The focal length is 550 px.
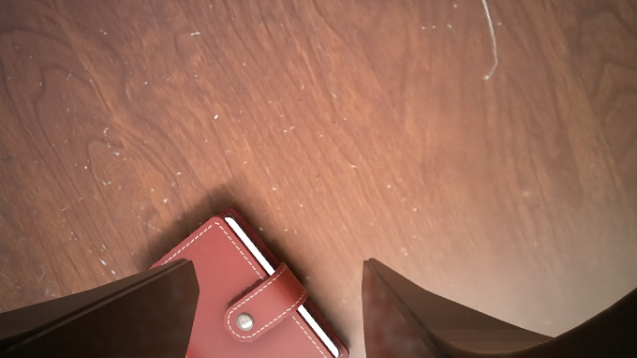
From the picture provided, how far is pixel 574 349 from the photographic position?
27 millimetres

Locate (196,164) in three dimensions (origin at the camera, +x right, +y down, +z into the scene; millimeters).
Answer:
(-65, -8, 293)

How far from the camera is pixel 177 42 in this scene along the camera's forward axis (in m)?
0.283

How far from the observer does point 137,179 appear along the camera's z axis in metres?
0.301

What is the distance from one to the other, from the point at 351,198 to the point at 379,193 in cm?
1.5

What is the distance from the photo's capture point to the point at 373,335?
0.101 metres

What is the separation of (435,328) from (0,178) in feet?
1.065

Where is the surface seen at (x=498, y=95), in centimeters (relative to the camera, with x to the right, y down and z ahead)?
(8.5, -4.0, 25.7)

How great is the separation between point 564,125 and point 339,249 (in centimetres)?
12.5

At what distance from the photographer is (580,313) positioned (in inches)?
10.55

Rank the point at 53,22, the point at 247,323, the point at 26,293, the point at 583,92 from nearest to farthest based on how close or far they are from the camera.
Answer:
the point at 583,92, the point at 247,323, the point at 53,22, the point at 26,293

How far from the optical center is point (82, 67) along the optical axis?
29.5 centimetres

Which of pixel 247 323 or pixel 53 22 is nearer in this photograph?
pixel 247 323

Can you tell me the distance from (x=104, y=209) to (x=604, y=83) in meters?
0.265

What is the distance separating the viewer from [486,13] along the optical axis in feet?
0.824

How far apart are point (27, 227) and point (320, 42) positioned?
0.203m

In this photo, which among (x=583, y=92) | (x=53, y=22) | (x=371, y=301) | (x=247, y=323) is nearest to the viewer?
(x=371, y=301)

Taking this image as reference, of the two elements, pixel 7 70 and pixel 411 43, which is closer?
pixel 411 43

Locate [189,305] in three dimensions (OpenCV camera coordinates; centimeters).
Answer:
(-2.8, 2.8, 11.9)

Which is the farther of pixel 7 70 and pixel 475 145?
pixel 7 70

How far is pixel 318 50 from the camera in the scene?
0.269 metres

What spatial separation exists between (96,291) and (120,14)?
237 millimetres

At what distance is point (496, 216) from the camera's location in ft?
0.877
